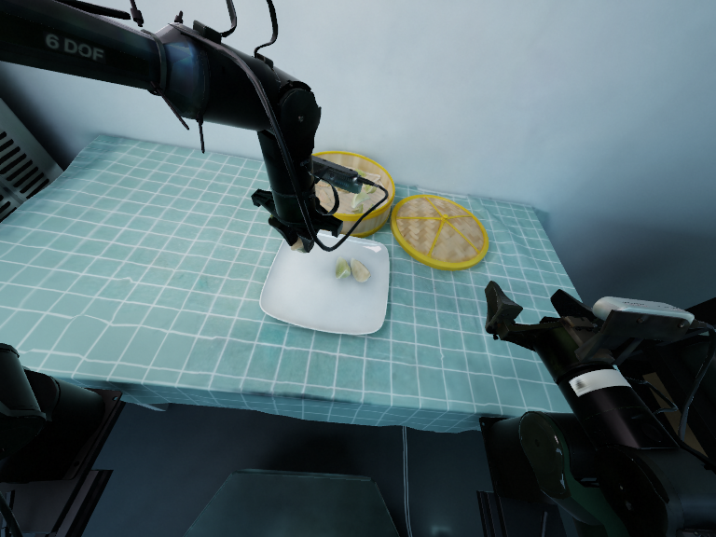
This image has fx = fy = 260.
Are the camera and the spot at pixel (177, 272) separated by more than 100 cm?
No
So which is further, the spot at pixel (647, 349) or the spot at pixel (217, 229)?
The spot at pixel (647, 349)
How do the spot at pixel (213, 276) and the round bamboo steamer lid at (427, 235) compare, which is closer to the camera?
The spot at pixel (213, 276)
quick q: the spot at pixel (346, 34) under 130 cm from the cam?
Yes
